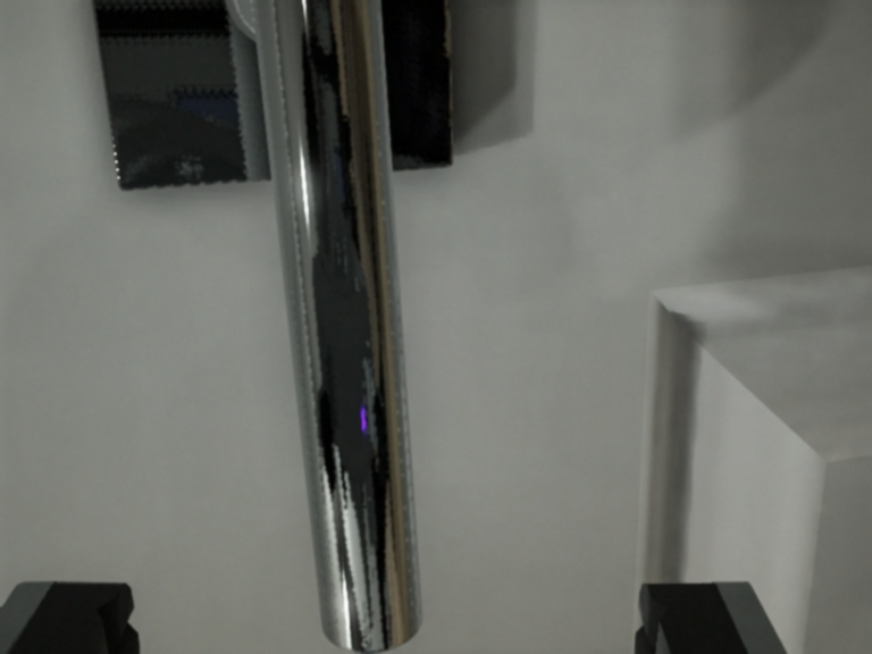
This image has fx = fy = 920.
### teleop check: sideways distance from claw to the spot at pixel <170, 61>, in m?
0.041m left.

### Estimate the gripper-frame move that brings the fingertips to the spot at pixel <175, 637>. In m, please.
0.054m left, 0.059m down and 0.066m forward.

### From the tips of the fingers, how far is it to the spot at pixel <270, 345>, in m?
~0.081m.

### the depth at the spot at pixel <170, 61>, in m?
~0.168m.

